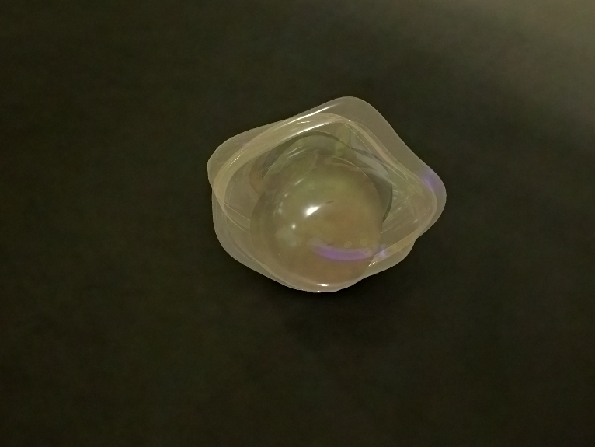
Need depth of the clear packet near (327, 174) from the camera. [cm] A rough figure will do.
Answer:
15
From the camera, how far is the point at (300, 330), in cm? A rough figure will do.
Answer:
17
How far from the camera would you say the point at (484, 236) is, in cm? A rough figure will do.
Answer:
18
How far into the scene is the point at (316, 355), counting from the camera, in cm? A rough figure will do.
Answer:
17
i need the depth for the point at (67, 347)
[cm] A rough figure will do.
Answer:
17
